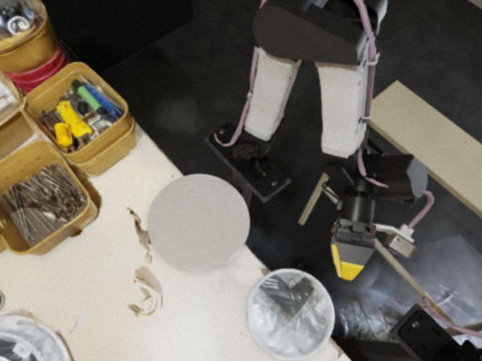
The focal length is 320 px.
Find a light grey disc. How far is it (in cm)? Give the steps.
Location: (204, 231)
Edges: (162, 258), (233, 187)
Size in the image = √((233 - 162)² + (258 - 187)²) = 100 px
Physical size ≈ 21.0 cm
Distance = focal length × physical size / size in the image = 320 × 21.0 / 100 = 67.2 cm
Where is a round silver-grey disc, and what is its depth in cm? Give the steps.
Location: (285, 312)
Edges: (252, 333), (329, 295)
Size in the image = √((329 - 252)² + (333 - 295)²) = 86 px
Physical size ≈ 16.5 cm
Distance = focal length × physical size / size in the image = 320 × 16.5 / 86 = 61.4 cm
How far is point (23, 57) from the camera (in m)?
0.617
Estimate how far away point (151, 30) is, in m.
1.860
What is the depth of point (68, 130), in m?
0.634
